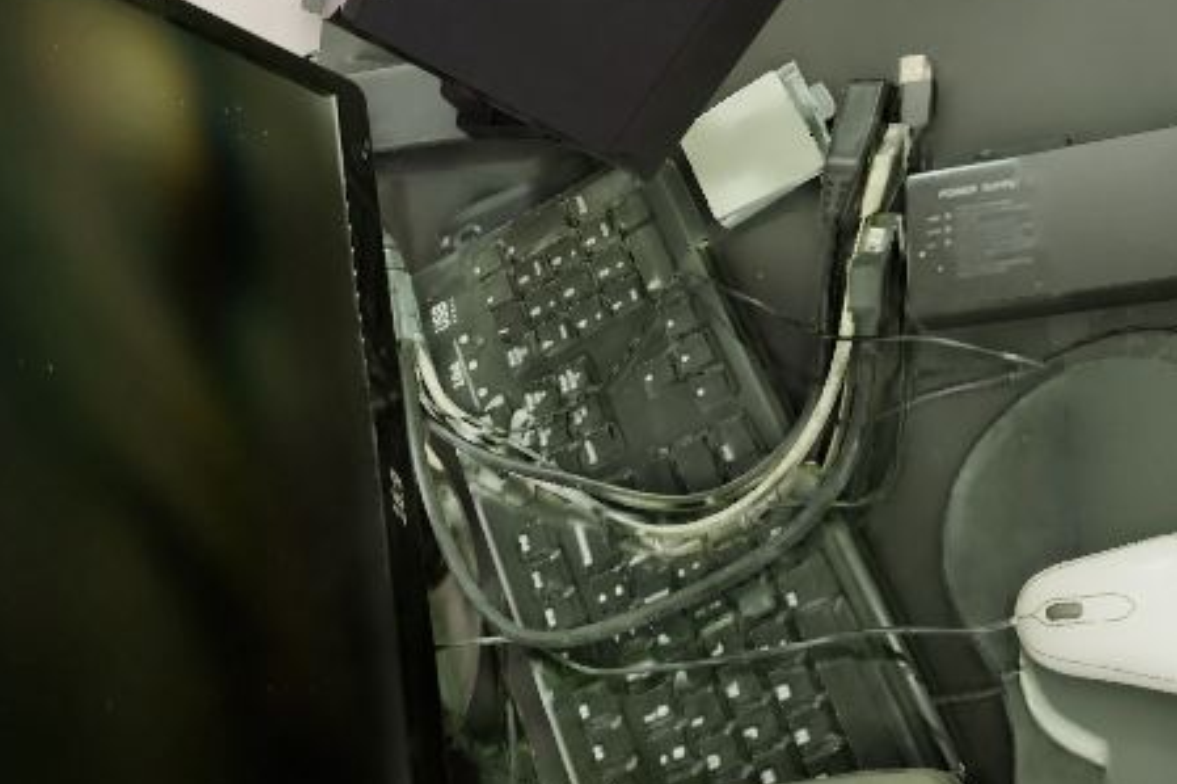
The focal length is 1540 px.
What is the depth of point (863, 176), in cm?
67.6
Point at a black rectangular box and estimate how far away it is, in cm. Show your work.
Pixel: (1073, 224)
Edges: (1059, 136), (1081, 311)
Apparent span = sqrt((1081 - 1059)^2 + (311 - 136)^2) = 176 px
Real span: about 7.4 cm
Depth = focal length * real span / apparent span = 1540 * 7.4 / 176 = 64.8 cm
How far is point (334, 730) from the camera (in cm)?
63.5
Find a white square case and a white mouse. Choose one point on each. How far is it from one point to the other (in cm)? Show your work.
White square case: pixel (766, 148), depth: about 71.3 cm
White mouse: pixel (1152, 586), depth: about 53.5 cm
Offset across the image: about 19.6 cm
Depth offset = 71.3 - 53.5 = 17.8 cm
Distance = sqrt(offset across the image^2 + depth offset^2) = sqrt(19.6^2 + 17.8^2) = 26.5 cm
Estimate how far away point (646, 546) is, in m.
0.677
